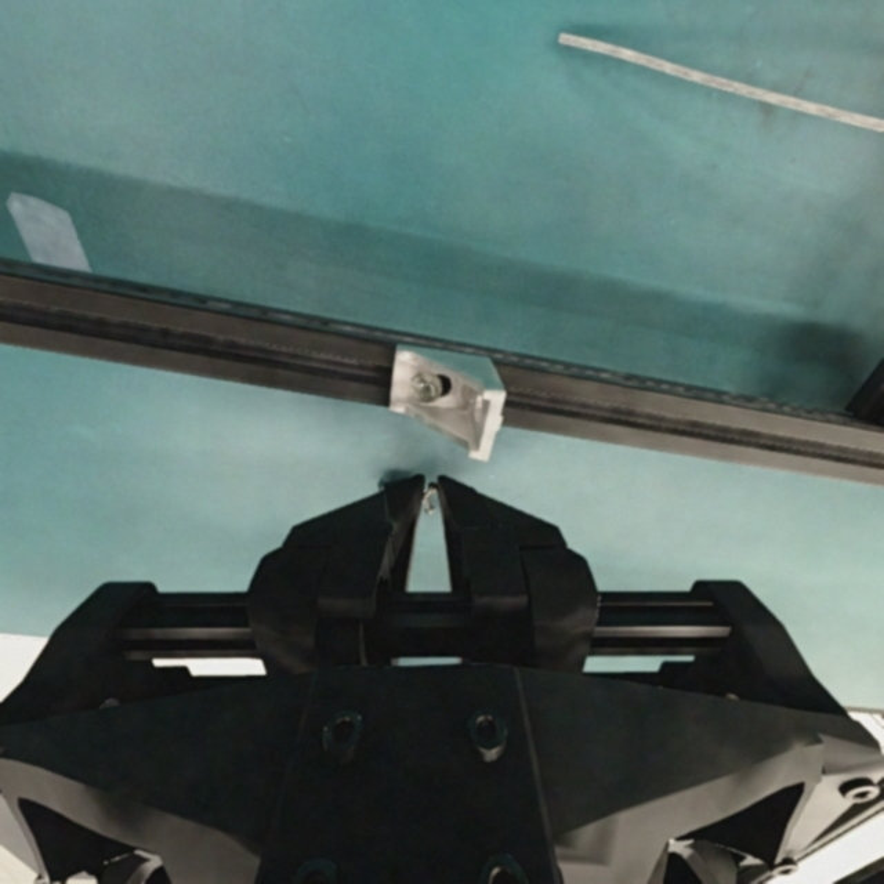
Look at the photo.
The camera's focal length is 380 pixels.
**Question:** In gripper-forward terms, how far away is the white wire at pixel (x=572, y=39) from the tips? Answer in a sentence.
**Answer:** The forward offset of the white wire at pixel (x=572, y=39) from the gripper's fingertips along the gripper's axis is 5 millimeters.

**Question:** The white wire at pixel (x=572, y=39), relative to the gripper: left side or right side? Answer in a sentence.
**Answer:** To grasp the white wire at pixel (x=572, y=39), the jaws have to slide right.

